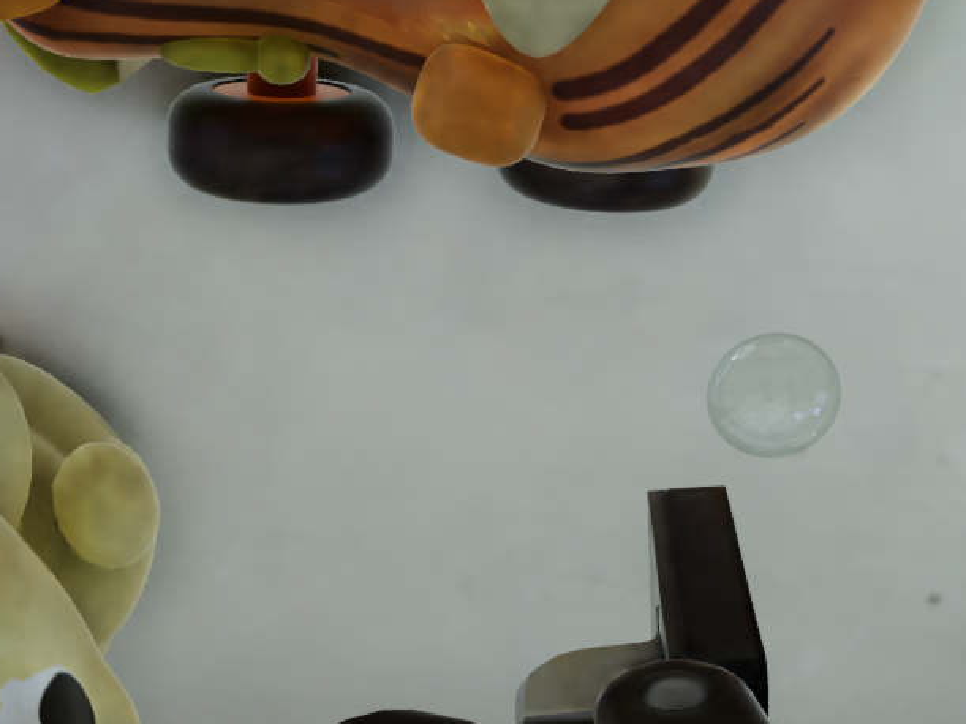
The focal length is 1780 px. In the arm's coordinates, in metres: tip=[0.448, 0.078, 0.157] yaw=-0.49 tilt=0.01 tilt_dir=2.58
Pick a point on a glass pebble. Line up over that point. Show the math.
Glass pebble: pixel (775, 373)
Going straight down, the gripper lands at: (769, 307)
Gap right in the image ≈ 0.000 m
Gap up in the image ≈ -0.008 m
Image right, in the arm's axes = (cos(yaw), sin(yaw)) = (cos(-0.49), sin(-0.49)) = (0.882, -0.471)
Image up, in the arm's axes = (-sin(yaw), cos(yaw)) = (0.471, 0.882)
Move = gap right × image right + gap up × image up = 0.000 × (0.882, -0.471) + (-0.008) × (0.471, 0.882) = (-0.004, -0.007) m
New position = tip + move = (0.448, 0.078) + (-0.004, -0.007) = (0.444, 0.071) m
Distance to move = √((-0.004)² + (-0.007)²) = 0.008 m
Already lined up (within 0.02 m)? 0.008 < 0.02, so yes
